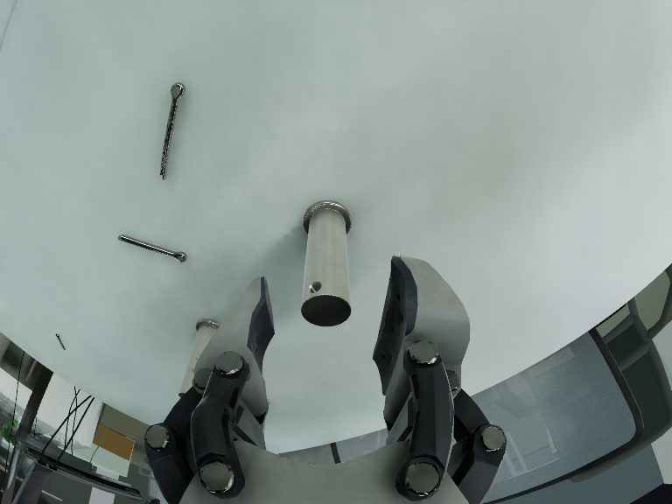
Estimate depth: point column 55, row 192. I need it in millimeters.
141 mm
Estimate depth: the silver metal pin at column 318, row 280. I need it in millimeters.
114 mm
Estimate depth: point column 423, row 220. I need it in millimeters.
165 mm
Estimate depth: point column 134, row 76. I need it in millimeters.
107 mm
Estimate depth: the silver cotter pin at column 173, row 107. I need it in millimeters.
117 mm
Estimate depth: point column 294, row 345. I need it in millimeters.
239 mm
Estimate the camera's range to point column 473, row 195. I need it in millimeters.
154 mm
